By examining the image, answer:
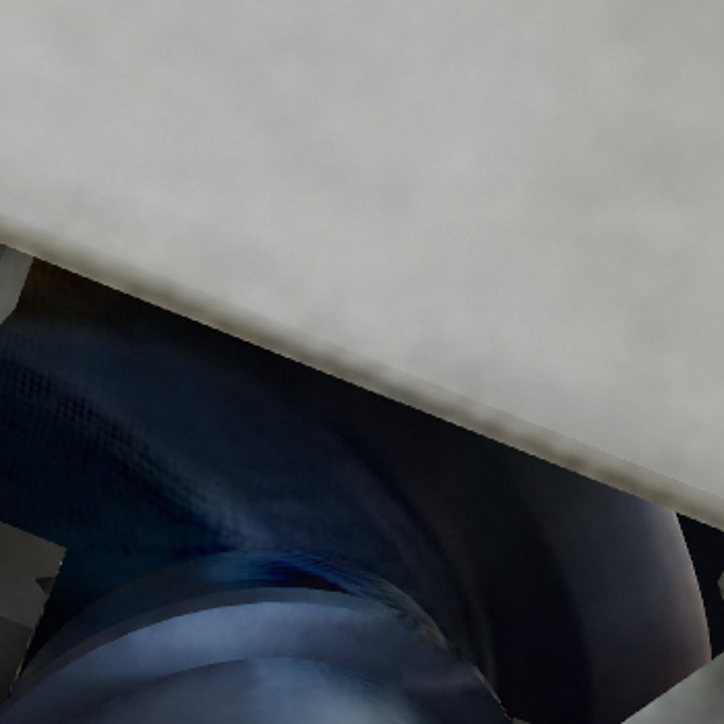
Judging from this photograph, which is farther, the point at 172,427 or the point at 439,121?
the point at 172,427

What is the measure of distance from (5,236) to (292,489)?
0.168 ft

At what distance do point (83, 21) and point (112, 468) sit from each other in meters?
0.057

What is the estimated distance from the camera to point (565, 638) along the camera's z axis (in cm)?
16.0

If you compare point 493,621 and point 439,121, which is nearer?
point 439,121

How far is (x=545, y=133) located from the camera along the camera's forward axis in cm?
9.9

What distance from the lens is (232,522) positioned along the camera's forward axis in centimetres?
14.3

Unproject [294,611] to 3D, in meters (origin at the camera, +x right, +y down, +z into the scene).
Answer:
(-0.005, 0.019, 0.114)

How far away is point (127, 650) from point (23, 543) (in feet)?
0.075

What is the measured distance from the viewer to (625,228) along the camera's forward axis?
101 mm

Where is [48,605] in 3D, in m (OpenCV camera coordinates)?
(-0.029, 0.023, 0.140)

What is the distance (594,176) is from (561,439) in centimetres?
1.8

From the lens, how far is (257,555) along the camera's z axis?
141 mm

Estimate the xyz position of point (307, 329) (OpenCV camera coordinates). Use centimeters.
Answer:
(-0.4, -0.2, 10.3)

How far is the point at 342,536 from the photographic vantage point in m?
0.145

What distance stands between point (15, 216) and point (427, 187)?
0.027 meters

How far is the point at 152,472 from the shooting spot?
14.4 centimetres

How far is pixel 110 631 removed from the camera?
0.116 meters

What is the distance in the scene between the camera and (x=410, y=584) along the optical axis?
14.5 centimetres
